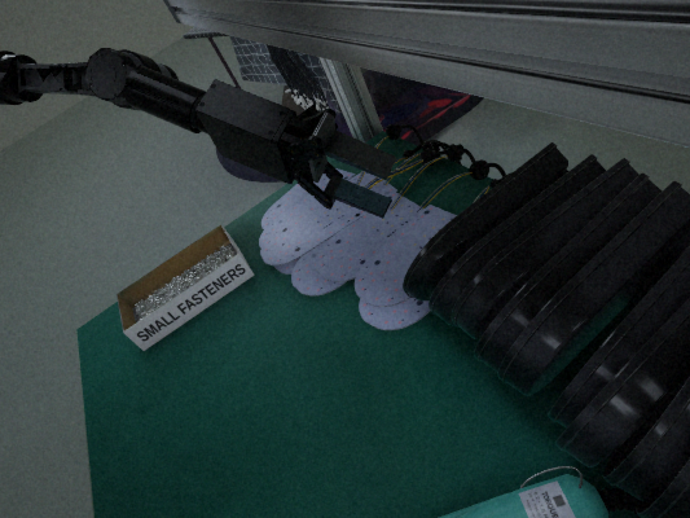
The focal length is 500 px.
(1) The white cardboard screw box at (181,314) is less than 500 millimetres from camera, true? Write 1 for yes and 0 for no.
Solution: 0
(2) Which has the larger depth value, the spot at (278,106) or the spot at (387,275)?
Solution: The spot at (387,275).
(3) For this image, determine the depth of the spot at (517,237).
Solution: ~410 millimetres.
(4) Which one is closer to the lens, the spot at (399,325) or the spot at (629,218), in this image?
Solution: The spot at (629,218).
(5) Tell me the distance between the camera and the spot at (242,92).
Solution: ~500 millimetres.
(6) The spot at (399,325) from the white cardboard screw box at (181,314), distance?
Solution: ~312 millimetres.
